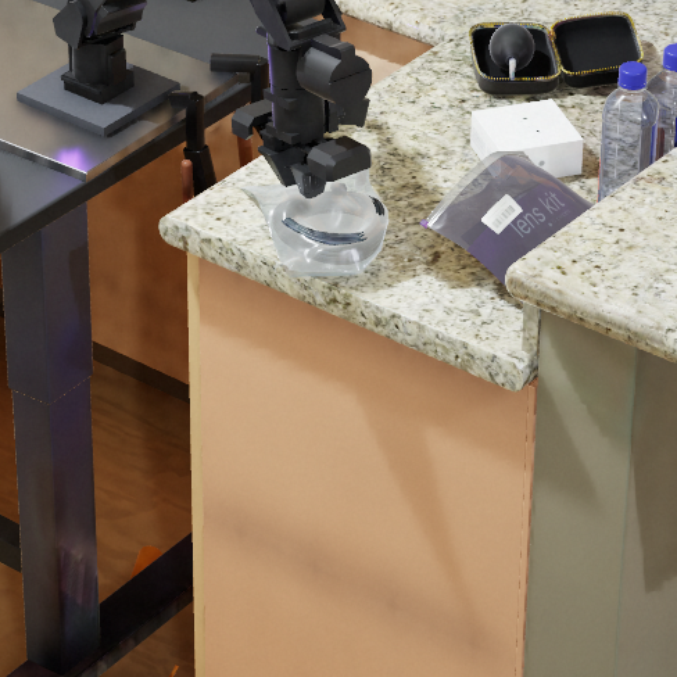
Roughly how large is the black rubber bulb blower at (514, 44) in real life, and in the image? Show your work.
True size ≈ 5.6 cm
Endpoints: (496, 63), (528, 31)
Apparent size = sqrt((528 - 496)^2 + (63 - 31)^2) = 45 px
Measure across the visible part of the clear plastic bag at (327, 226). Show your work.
True size ≈ 13.0 cm
Endpoints: (270, 234), (388, 218)
Apparent size = sqrt((388 - 270)^2 + (234 - 218)^2) = 119 px
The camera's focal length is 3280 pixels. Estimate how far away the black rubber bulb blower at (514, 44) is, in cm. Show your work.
Depth = focal length * true size / apparent size = 3280 * 5.6 / 45 = 408.2 cm
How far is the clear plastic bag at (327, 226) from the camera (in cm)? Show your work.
Depth = focal length * true size / apparent size = 3280 * 13.0 / 119 = 358.3 cm
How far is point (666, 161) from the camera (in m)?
3.544
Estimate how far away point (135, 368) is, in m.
4.929
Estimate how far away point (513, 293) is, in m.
3.375
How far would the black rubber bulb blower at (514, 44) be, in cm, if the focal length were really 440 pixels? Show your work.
Depth = focal length * true size / apparent size = 440 * 5.6 / 45 = 54.8 cm
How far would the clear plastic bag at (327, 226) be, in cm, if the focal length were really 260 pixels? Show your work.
Depth = focal length * true size / apparent size = 260 * 13.0 / 119 = 28.4 cm
